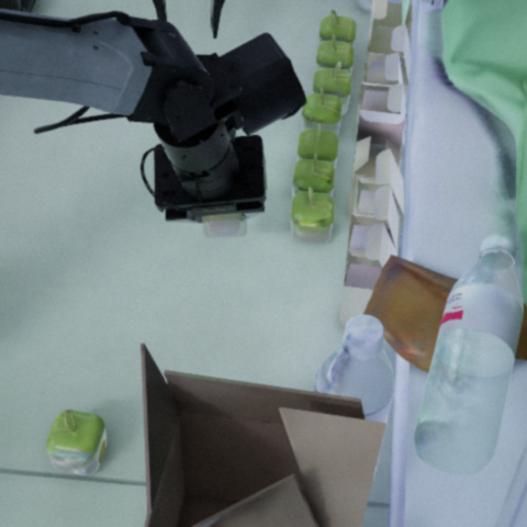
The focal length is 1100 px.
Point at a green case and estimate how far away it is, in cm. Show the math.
Pixel: (85, 432)
Endpoints: (50, 429), (100, 439)
Apparent span = sqrt((100 - 50)^2 + (439 - 429)^2) = 51 px
True span ≈ 4.6 cm
Depth = focal length * true span / apparent span = 1100 * 4.6 / 51 = 99.2 cm
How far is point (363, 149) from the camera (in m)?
1.187
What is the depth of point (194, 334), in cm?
110.6
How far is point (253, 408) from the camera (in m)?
0.865
